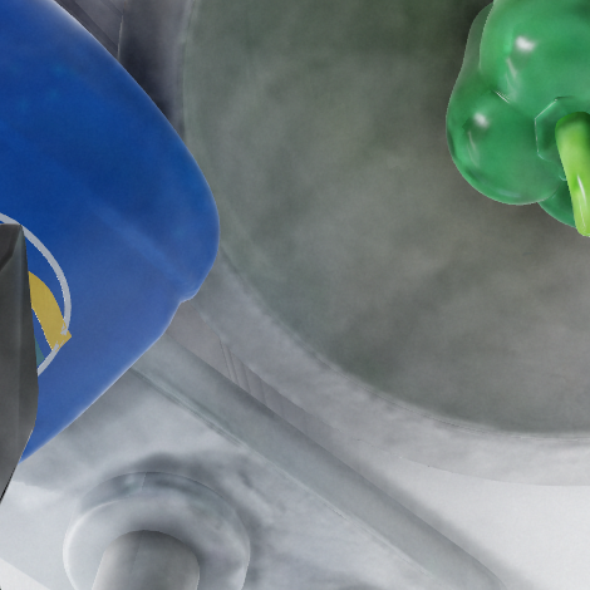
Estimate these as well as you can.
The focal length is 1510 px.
Prompt: Say whether pixel [529, 576] sits closer to the lens than pixel [565, 4] does.
Response: no

Prompt: Say whether pixel [527, 3] sits closer to the lens than pixel [369, 48] does.
Response: yes

Prompt: Let me know the depth of pixel [247, 281].
Response: 29.5 centimetres

Prompt: I'd like the distance from the camera to pixel [196, 467].
Response: 30.1 centimetres

Prompt: What's the camera depth reading for pixel [217, 101]?
Response: 29.2 centimetres

Prompt: Now find how far pixel [217, 101] is from pixel [196, 467].
Response: 7.2 centimetres

